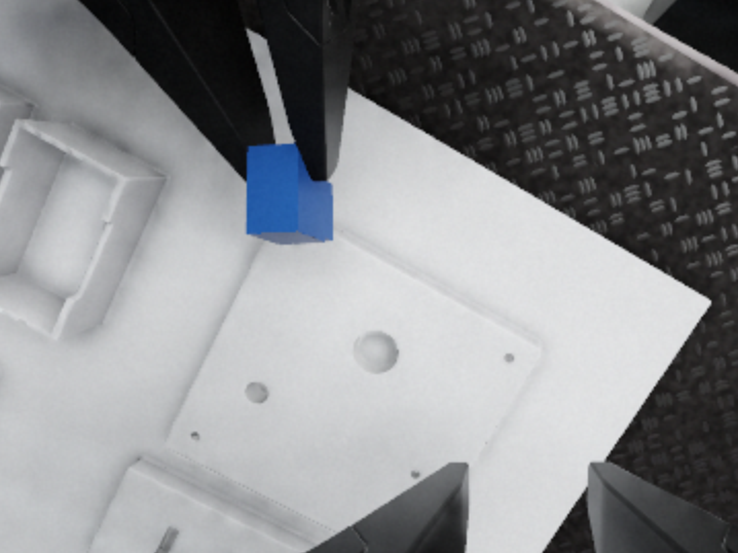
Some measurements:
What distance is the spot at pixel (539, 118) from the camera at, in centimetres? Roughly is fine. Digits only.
16

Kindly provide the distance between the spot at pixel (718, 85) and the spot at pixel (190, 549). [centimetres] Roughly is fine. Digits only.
28

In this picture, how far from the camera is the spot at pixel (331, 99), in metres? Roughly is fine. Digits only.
0.11

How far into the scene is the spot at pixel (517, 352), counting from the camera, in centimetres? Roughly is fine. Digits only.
17

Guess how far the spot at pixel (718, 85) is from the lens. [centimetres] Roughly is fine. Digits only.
14

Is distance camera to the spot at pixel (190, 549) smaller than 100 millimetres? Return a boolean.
False

